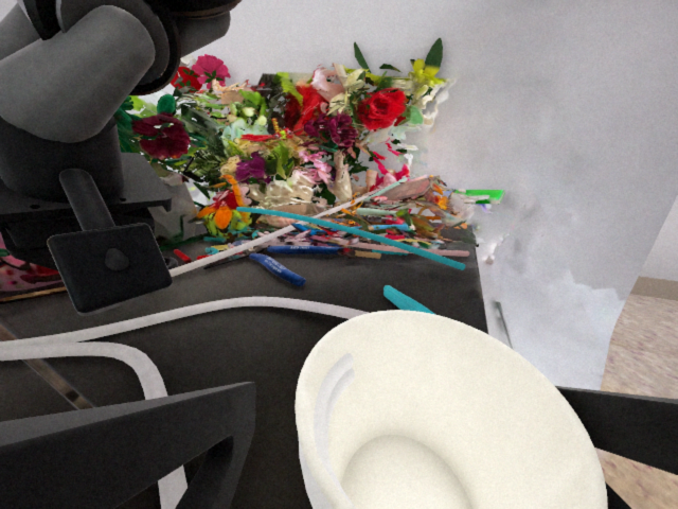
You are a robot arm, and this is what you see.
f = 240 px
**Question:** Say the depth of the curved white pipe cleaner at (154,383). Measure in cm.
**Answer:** 10.2 cm

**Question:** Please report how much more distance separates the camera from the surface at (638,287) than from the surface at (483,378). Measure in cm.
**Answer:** 104.2 cm

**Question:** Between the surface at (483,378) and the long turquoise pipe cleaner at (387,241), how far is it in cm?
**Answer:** 17.8 cm

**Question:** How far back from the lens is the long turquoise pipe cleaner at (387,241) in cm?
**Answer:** 24.0 cm

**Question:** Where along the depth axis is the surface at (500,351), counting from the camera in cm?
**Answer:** 6.5 cm

